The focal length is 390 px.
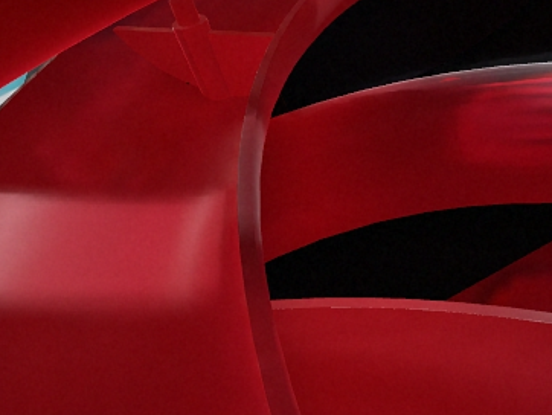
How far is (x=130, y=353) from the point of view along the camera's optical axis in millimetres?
50

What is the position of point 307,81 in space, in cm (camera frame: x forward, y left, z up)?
(13.2, -1.2, 4.0)

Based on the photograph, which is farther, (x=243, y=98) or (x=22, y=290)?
(x=243, y=98)

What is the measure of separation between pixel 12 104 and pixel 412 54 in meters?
0.103

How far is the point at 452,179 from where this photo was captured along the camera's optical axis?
0.255 feet

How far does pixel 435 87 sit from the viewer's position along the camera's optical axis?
8.3 centimetres

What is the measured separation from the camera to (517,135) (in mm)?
72

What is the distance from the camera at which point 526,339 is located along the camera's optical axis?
0.042m

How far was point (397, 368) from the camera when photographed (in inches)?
1.98

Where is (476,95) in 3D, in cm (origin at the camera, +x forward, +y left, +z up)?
(7.7, -4.2, 2.3)

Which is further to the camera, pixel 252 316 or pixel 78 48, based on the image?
pixel 78 48

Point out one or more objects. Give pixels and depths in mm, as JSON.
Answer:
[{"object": "red ring", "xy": [503, 138], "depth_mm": 73}]

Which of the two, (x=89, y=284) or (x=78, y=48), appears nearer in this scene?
(x=89, y=284)

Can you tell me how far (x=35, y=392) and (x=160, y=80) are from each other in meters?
0.063

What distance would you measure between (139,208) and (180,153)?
1.5 cm

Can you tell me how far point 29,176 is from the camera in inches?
2.58

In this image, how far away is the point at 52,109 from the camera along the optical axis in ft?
0.242

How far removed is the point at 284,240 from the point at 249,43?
0.039m
